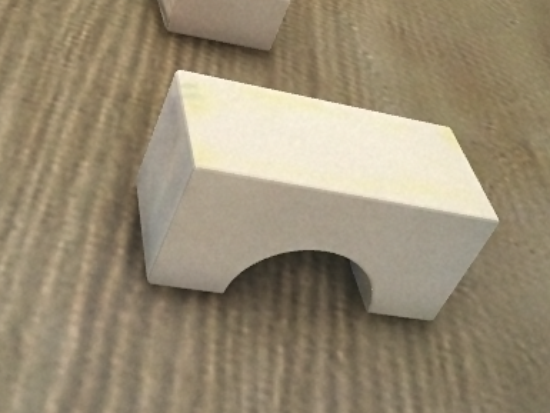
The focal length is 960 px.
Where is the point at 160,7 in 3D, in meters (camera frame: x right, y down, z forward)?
(-0.031, -0.054, 0.258)

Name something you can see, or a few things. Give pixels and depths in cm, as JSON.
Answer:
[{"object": "natural wooden arch block", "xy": [256, 189], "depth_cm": 16.6}, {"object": "square wooden block", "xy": [230, 9], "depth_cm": 25.2}]

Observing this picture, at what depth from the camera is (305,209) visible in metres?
0.172

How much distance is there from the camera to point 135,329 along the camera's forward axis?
16.8cm

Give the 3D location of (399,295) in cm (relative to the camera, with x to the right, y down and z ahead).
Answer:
(2.5, 1.8, 19.2)

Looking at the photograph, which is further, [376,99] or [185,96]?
[376,99]

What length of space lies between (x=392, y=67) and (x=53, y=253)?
143mm

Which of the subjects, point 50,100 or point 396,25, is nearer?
point 50,100

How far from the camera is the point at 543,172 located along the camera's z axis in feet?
0.884

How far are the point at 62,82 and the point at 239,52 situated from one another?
0.191 feet

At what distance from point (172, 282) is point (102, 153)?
1.58 inches

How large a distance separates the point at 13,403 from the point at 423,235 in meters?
0.080

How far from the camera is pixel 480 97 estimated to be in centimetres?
29.2

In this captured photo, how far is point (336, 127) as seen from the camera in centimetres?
18.7

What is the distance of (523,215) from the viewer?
247 mm

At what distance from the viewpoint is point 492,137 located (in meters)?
0.274

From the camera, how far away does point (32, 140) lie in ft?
0.650
